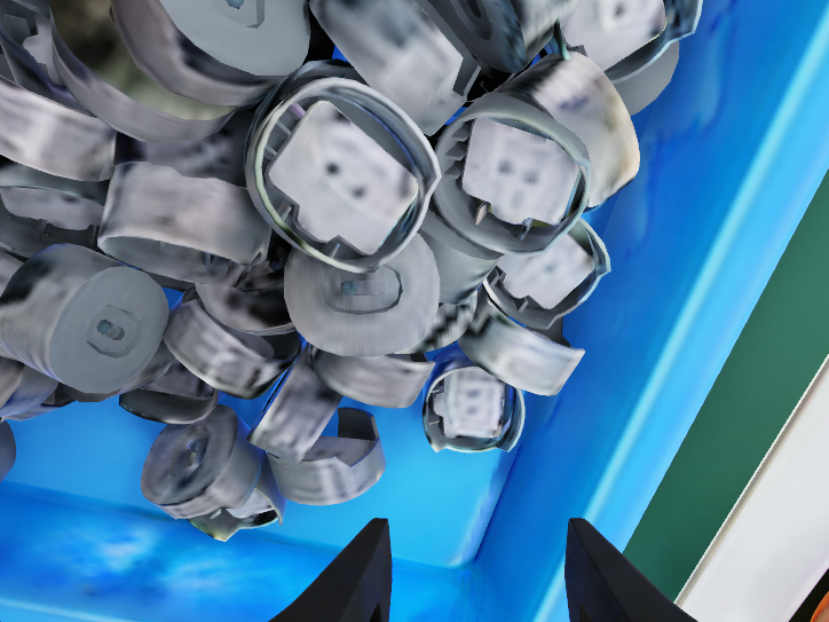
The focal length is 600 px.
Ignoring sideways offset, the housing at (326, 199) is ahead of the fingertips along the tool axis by 0.7 cm.
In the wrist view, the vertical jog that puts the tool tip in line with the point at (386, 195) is 6.2 cm up.
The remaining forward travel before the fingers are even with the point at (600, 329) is 4.4 cm.
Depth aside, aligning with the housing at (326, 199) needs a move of 2.5 cm left and 6.2 cm up.
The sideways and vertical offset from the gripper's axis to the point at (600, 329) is 2.9 cm right and 2.6 cm up.
